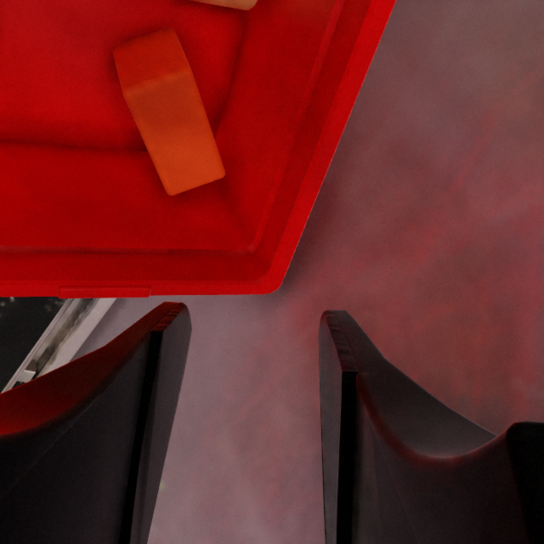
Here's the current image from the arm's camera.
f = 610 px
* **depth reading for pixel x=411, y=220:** 0.178 m
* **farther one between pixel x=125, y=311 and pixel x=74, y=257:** pixel x=125, y=311
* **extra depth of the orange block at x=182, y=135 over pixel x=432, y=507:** 0.144 m
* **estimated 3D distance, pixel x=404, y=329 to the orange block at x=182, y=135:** 0.094 m
